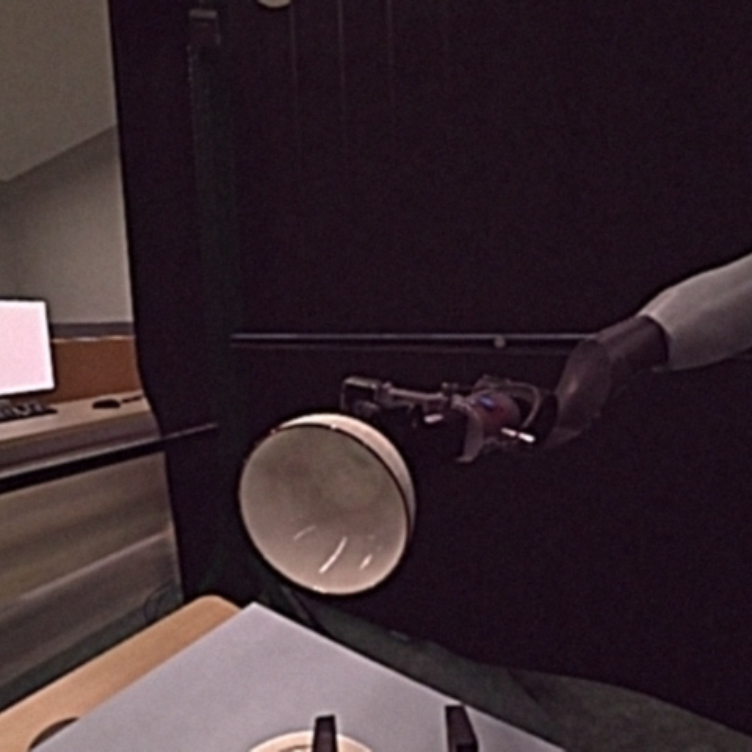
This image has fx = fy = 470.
What's the forward offset of the small white bowl at column 340, row 527 from the fingertips along the tool axis, in millimetres?
175 millimeters along the approach axis.

Lining up with the small white bowl at column 340, row 527 — what's the left/right and up/down move for the gripper, in millimetres?
Go 21 millimeters to the left and 12 millimeters up.

How far apart are the jaw tips and the surface at column 368, row 716, in millimetres?
That's about 365 millimeters.

Forward distance along the approach axis, fingertips to the surface at column 415, row 741, in millimetres?
That'd be 260 millimeters.

hmm, the surface at column 271, row 697... left of my hand or right?
My answer: left.

Does the surface at column 415, row 741 sit on the left-hand side of the gripper in this picture? (Y/N)
N

